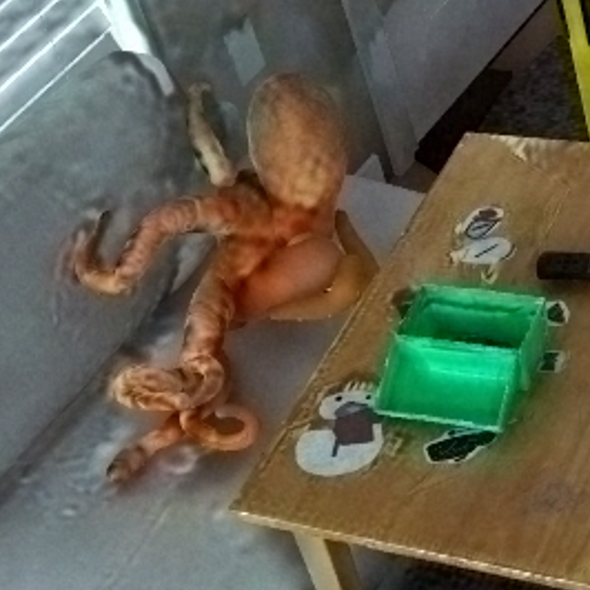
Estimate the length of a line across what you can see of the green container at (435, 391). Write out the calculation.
Actual size ≈ 14.9 cm
Edge pixels: (392, 345), (538, 367)
Size in pixels = sqrt((538 - 392)^2 + (367 - 345)^2) = 148 px
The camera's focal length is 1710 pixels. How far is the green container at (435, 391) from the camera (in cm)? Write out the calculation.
Depth = focal length * actual size / size in pixels = 1710 * 14.9 / 148 = 172.2 cm
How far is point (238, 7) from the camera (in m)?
3.100
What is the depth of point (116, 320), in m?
2.676
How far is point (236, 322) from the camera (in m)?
2.697
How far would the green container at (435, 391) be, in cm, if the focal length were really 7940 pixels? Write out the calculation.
Depth = focal length * actual size / size in pixels = 7940 * 14.9 / 148 = 799.4 cm
